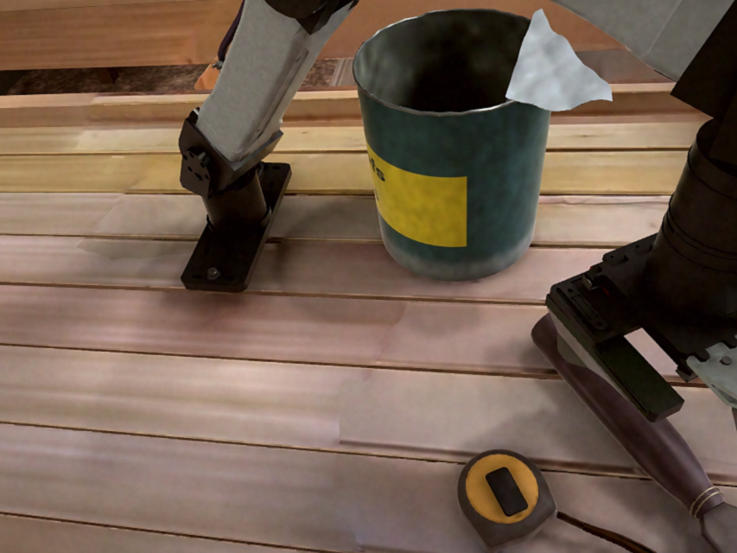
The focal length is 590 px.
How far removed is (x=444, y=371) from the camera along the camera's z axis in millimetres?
535

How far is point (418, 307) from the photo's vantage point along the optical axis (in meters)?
0.580

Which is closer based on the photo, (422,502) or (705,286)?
(705,286)

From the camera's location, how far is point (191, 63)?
4.112ft

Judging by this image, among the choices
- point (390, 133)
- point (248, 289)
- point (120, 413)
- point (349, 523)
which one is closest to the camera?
point (349, 523)

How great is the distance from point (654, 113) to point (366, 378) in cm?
51.0

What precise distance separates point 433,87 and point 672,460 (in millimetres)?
407

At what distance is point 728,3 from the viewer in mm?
221

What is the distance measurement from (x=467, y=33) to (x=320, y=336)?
32.4cm

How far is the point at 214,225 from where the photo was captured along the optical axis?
0.637 meters

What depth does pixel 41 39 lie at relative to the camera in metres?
1.261

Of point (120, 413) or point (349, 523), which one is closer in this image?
point (349, 523)

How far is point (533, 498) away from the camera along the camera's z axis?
418mm

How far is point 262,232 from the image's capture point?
0.638 m

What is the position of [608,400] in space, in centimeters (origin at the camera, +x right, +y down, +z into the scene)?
(18.3, 9.4, 45.2)

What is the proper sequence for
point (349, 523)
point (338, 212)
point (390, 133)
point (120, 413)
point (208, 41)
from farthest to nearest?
point (208, 41), point (338, 212), point (120, 413), point (390, 133), point (349, 523)

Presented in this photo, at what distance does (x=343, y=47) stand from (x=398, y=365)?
83.1 cm

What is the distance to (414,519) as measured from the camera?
0.447 meters

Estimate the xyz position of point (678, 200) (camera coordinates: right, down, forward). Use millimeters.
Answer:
(159, -39, 304)

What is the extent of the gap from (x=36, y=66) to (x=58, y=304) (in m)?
0.929

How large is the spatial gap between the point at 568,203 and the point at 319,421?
0.360 m

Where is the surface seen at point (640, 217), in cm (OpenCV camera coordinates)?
(28.6, -6.2, 62.4)

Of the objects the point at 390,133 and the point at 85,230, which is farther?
the point at 85,230
